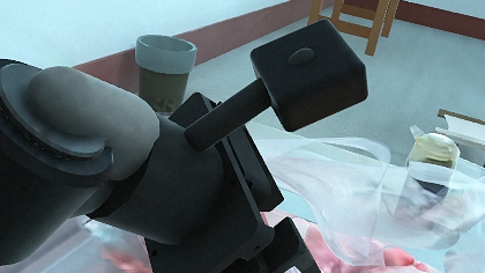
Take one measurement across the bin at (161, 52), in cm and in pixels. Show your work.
Real span ≈ 19.5 cm
Edge pixels: (138, 70), (188, 77)
Span in pixels = √((188 − 138)² + (77 − 70)²) = 50 px
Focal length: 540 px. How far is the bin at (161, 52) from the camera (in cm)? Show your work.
Depth = focal length × real span ÷ span in pixels = 540 × 19.5 ÷ 50 = 210.6 cm
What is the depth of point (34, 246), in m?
0.193
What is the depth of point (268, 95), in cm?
24.4
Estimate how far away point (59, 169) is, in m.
0.169
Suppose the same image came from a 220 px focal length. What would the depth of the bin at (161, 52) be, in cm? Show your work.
Depth = focal length × real span ÷ span in pixels = 220 × 19.5 ÷ 50 = 85.8 cm
